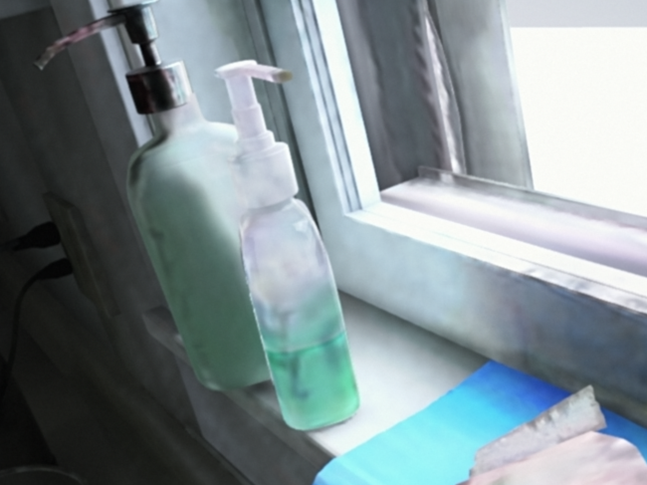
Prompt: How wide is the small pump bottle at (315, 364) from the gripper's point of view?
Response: 1.6 in

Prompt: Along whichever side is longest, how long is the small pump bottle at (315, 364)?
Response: 4.3 in

